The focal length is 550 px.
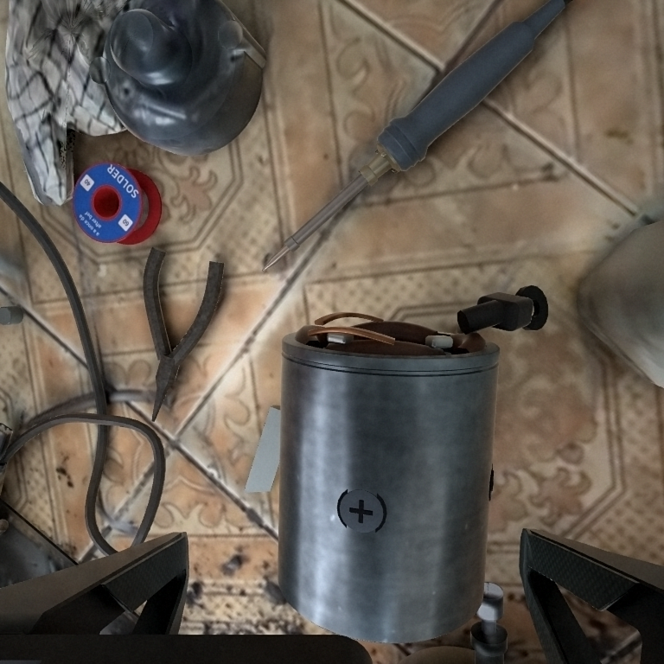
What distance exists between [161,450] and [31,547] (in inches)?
6.78

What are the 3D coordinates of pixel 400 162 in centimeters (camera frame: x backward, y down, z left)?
(-31.1, -9.6, -3.9)

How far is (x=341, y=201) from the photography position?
32.2 centimetres

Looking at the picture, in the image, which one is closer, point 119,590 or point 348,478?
point 119,590

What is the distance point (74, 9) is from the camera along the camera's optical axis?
0.340m

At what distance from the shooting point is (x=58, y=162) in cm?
35.8

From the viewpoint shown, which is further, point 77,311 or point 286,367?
point 77,311

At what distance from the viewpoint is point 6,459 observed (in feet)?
1.323

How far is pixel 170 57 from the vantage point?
0.988 ft

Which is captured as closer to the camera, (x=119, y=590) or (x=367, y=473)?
(x=119, y=590)

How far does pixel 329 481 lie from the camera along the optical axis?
0.186 m

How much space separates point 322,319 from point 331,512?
83mm

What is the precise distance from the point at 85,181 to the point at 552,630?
1.166 ft

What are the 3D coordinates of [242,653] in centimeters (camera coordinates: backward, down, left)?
(-7.7, 4.5, 1.3)

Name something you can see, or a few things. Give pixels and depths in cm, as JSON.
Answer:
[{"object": "dark grey end cap", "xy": [170, 56], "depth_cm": 30.1}, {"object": "blue grey soldering iron", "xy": [487, 60], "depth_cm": 29.7}, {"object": "dark grey cord", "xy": [54, 258], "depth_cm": 35.3}, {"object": "grey motor housing", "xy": [362, 507], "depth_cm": 18.2}]

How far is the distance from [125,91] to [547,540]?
0.330 metres

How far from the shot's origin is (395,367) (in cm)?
17.5

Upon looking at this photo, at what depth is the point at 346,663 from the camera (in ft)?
0.246
